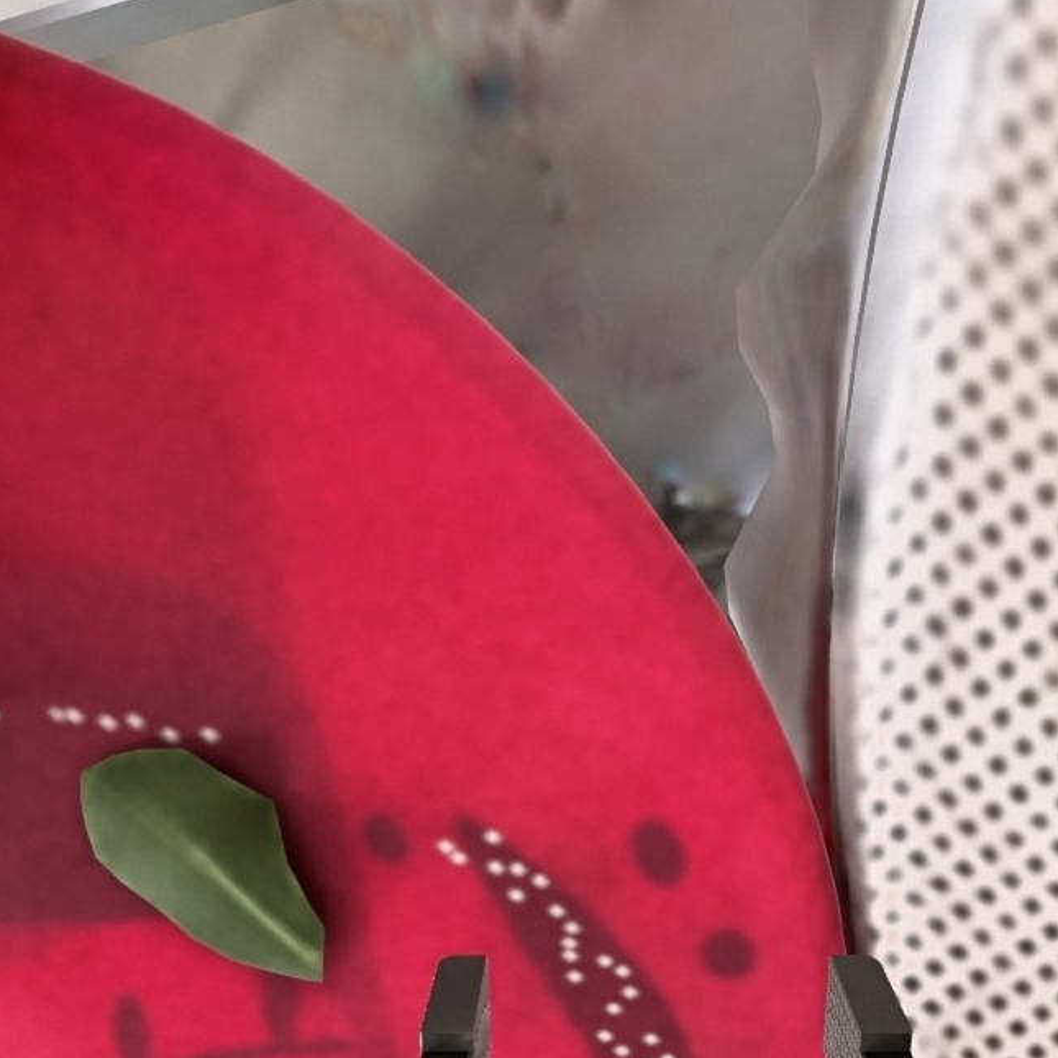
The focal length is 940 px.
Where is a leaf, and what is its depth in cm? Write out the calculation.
Pixel: (223, 840)
Edge pixels: (80, 779), (319, 920)
Span in pixels = sqrt((319 - 80)^2 + (920 - 779)^2) = 277 px
Actual span: about 6.0 cm
Distance = focal length * actual span / span in pixels = 940 * 6.0 / 277 = 20.4 cm
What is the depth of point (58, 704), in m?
0.20
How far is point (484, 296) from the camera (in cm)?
95.8
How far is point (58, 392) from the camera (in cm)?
18.5
